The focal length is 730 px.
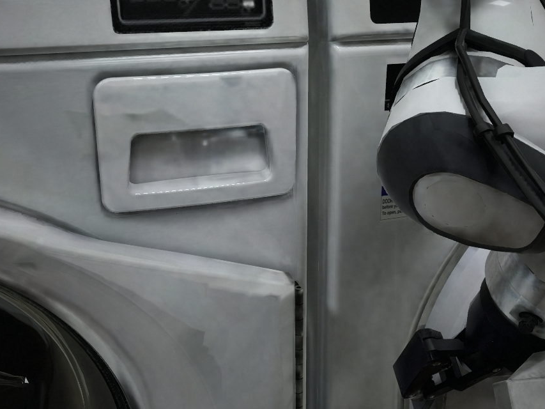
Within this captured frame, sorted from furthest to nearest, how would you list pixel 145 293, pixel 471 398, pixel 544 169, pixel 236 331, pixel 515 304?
pixel 471 398 → pixel 236 331 → pixel 145 293 → pixel 515 304 → pixel 544 169

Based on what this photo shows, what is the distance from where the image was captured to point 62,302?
0.492 m

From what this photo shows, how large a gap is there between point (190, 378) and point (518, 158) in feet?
0.969

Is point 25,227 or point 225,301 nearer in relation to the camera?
point 25,227

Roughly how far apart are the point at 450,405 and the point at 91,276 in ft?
1.020

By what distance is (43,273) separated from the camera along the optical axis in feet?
1.571

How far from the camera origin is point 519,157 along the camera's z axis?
0.345 m

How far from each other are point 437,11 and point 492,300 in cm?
19.0

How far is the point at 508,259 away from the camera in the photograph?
451 mm

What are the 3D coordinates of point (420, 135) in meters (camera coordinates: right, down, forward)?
(0.077, -0.036, 0.380)

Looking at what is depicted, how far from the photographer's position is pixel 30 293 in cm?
48.9

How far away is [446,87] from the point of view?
385mm

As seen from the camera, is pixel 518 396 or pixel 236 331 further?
pixel 236 331

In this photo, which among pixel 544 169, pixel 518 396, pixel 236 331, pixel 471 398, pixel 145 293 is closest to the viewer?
pixel 544 169

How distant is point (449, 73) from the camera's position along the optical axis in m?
0.393

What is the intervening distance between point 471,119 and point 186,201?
225 millimetres

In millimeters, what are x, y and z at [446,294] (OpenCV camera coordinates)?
(145, 75, 605)

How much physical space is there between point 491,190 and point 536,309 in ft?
0.372

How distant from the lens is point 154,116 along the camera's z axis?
49.4cm

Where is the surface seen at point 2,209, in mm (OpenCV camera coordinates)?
(-180, 3, 491)

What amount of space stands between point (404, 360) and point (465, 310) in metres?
0.073

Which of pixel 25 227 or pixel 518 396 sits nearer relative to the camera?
pixel 518 396

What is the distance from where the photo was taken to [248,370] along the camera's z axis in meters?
0.550
